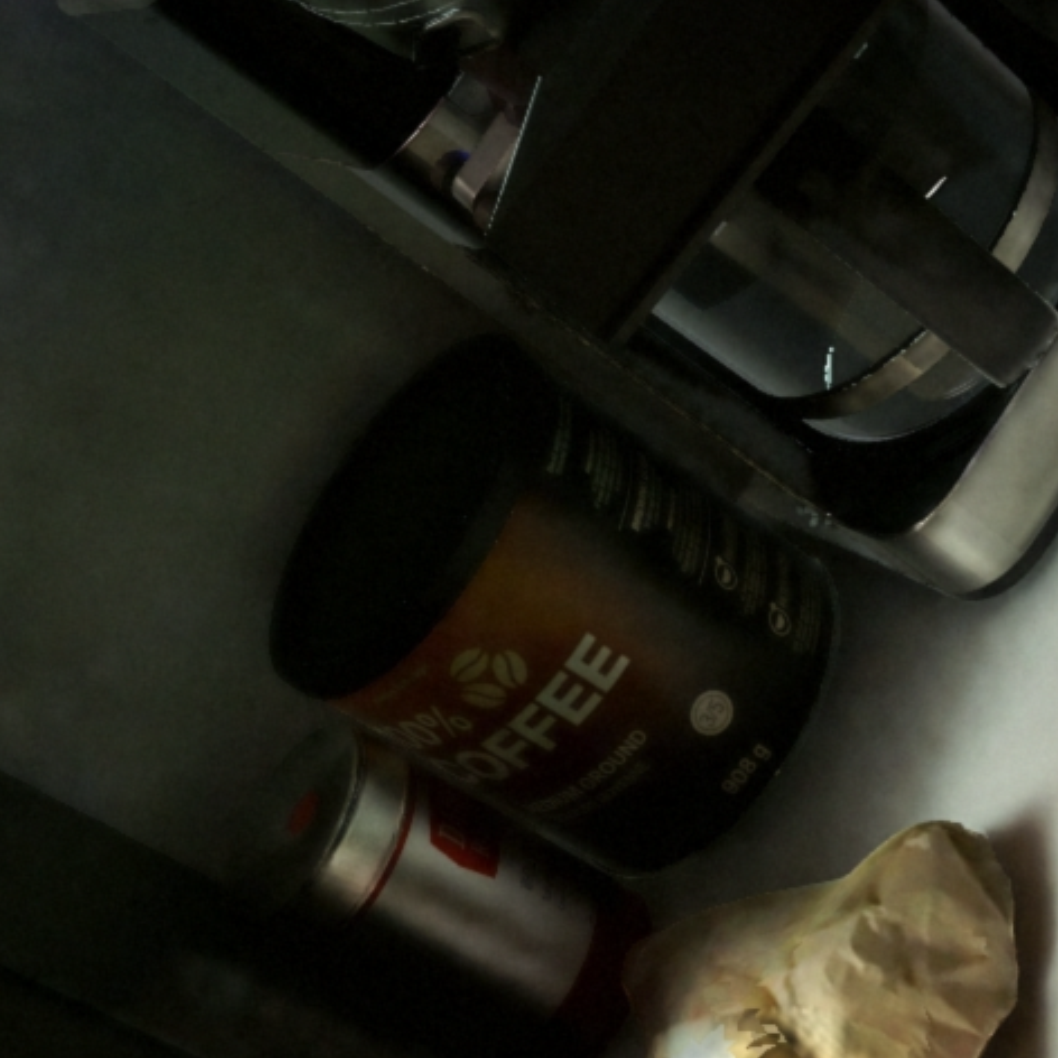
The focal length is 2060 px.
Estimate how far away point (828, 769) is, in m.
0.76
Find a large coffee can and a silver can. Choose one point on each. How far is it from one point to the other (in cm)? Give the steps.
Large coffee can: pixel (682, 707), depth ~ 76.0 cm
Silver can: pixel (552, 956), depth ~ 76.3 cm
Difference in the image plane ~ 10.4 cm
Depth difference = 76.3 - 76.0 = 0.3 cm
Distance = sqrt(difference in the image plane**2 + depth difference**2) = sqrt(10.4**2 + 0.3**2) = 10.4 cm
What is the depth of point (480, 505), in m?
0.71
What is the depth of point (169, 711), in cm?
89.6
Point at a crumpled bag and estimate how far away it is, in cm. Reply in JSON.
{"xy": [805, 991], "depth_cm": 61.2}
